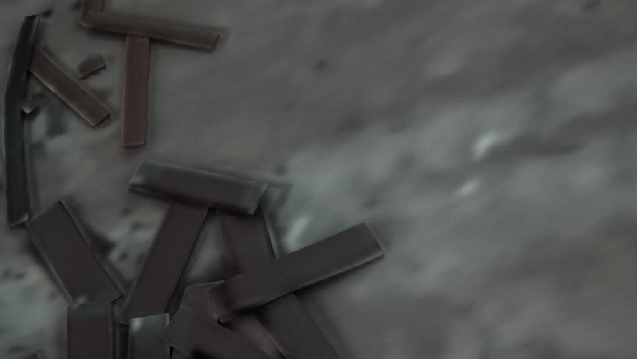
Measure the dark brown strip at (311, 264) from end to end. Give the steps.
Real span ≈ 7.1 cm
Endpoints: (213, 306), (374, 238)
Span in pixels = √((374 − 213)² + (306 − 238)²) = 175 px
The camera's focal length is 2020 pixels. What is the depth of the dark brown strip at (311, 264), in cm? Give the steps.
Distance from the camera = focal length × real span ÷ span in pixels = 2020 × 7.1 ÷ 175 = 82.0 cm
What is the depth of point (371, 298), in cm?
80.5
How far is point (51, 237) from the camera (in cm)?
85.7
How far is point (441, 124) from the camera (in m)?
0.851
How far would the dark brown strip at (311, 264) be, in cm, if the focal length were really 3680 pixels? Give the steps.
Distance from the camera = focal length × real span ÷ span in pixels = 3680 × 7.1 ÷ 175 = 149.3 cm
